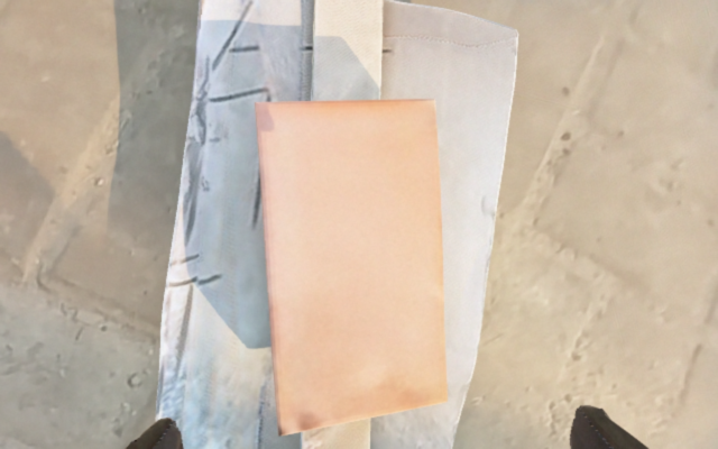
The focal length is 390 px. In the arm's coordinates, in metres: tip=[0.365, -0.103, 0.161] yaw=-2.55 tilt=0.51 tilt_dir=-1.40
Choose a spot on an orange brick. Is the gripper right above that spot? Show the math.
Orange brick: pixel (364, 222)
Going straight down, the gripper lands at: (329, 333)
Error right in the picture ≈ 0.018 m
Error up in the picture ≈ 0.049 m
Picture right, in the arm's axes = (cos(yaw), sin(yaw)) = (cos(-2.55), sin(-2.55)) = (-0.830, -0.558)
Picture up, in the arm's axes = (-sin(yaw), cos(yaw)) = (0.558, -0.830)
Move = error right × picture right + error up × picture up = 0.018 × (-0.830, -0.558) + 0.049 × (0.558, -0.830) = (0.012, -0.051) m
Target = tip + move = (0.365, -0.103) + (0.012, -0.051) = (0.377, -0.154) m
Distance to move = √(0.012² + (-0.051)²) = 0.052 m
Lined up (within 0.02 m)? 0.052 ≥ 0.02, so no
